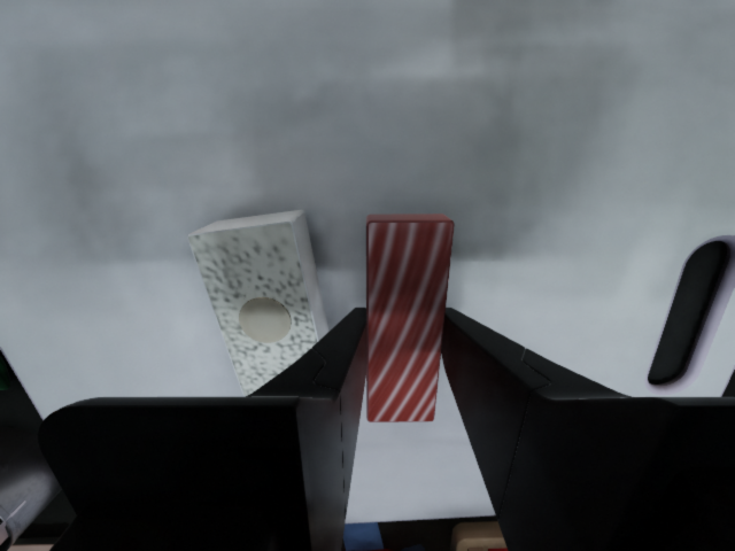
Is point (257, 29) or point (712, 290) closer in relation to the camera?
point (257, 29)

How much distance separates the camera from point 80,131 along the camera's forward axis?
11.2 cm

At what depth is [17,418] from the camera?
17.1cm

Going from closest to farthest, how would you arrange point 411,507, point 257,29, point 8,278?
point 257,29
point 8,278
point 411,507

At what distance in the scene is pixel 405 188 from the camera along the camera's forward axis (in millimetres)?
121

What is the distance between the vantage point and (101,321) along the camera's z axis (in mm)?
141

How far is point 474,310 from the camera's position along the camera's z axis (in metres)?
0.141

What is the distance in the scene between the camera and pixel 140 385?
0.154 meters

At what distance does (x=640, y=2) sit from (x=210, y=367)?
0.719ft

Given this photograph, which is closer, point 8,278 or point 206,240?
point 206,240

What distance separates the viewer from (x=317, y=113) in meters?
0.111

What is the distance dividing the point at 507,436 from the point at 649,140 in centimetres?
12.5

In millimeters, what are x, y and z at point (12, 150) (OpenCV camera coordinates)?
(-132, -46, 114)

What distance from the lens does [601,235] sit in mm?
129

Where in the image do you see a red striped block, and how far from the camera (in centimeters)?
[400, 361], 10.4 centimeters

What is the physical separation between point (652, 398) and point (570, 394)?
2.1 cm

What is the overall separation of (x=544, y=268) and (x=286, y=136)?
119mm

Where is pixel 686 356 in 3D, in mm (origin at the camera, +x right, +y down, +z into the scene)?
(166, 42, 160)
